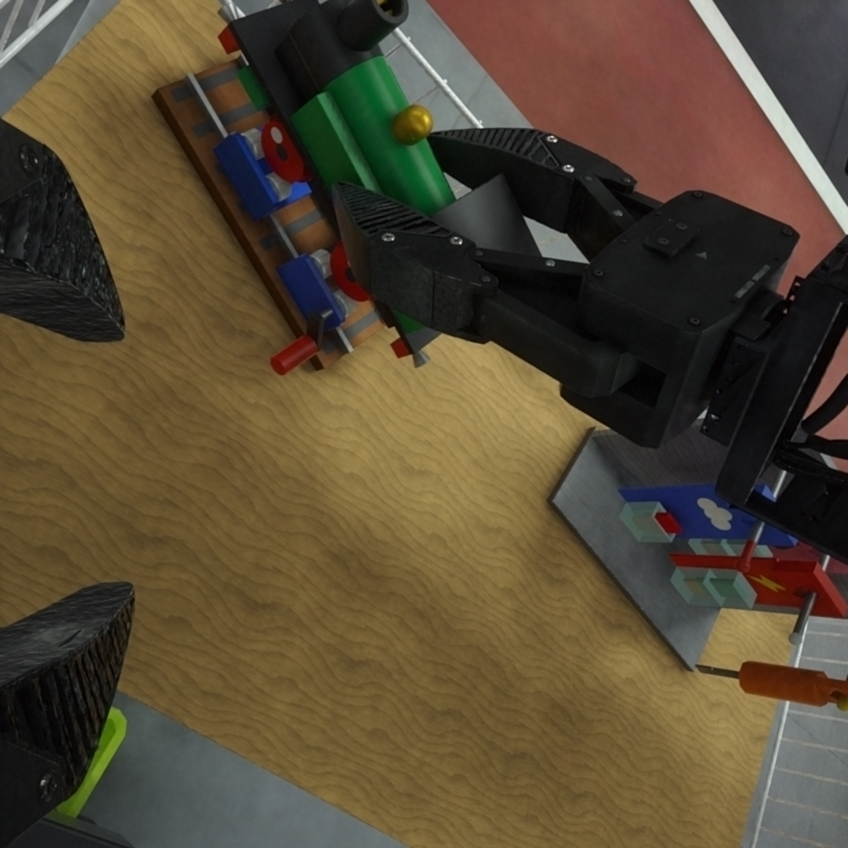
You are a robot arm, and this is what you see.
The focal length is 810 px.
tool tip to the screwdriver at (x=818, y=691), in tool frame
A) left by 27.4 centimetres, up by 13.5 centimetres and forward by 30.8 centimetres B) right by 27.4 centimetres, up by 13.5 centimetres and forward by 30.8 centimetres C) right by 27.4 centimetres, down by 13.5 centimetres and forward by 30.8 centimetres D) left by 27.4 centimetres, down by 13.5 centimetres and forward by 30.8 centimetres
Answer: C)
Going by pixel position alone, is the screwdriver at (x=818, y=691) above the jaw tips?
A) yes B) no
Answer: B)
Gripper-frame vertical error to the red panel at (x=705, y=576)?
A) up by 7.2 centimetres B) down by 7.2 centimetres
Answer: B)
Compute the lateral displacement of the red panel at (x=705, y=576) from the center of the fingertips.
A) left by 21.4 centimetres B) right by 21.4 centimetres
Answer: B)
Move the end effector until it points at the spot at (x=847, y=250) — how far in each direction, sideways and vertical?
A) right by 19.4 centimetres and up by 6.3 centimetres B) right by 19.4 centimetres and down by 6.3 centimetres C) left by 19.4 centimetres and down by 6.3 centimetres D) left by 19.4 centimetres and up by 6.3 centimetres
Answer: A)
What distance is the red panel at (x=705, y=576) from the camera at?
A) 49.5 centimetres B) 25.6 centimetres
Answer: A)
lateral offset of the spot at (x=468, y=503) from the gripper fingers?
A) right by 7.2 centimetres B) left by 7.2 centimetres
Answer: A)
